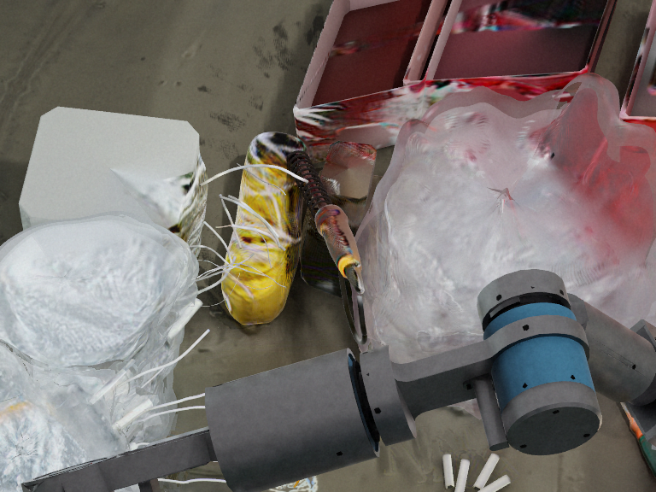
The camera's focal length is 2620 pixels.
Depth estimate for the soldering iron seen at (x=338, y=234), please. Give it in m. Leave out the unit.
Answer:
2.11
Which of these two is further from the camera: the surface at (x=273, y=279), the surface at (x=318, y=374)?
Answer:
surface at (x=273, y=279)
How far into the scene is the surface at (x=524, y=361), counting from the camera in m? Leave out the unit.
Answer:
1.60
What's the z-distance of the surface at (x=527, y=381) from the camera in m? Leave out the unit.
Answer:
1.59
